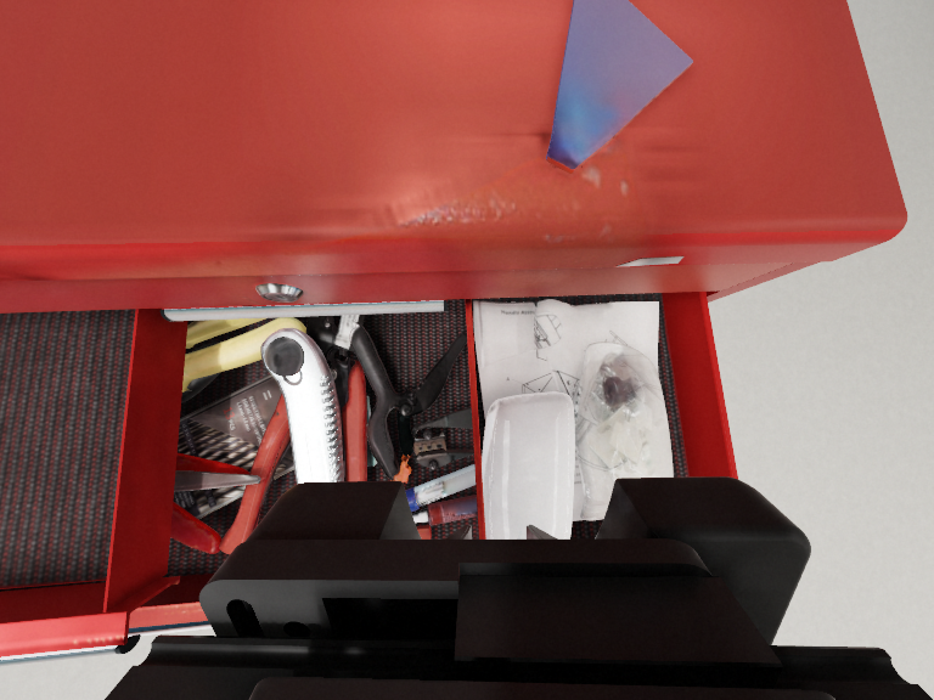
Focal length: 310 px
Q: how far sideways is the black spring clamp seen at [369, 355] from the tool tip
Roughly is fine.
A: Left 10 cm.
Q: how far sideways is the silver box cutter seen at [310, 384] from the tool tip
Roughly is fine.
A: Left 13 cm.
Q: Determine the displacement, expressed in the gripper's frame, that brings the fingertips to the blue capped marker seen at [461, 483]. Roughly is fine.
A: Left 2 cm, then down 5 cm, then forward 8 cm.
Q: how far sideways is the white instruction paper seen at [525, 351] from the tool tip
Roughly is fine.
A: Right 2 cm.
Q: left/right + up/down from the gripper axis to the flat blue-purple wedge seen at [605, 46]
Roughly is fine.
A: Right 4 cm, then up 21 cm.
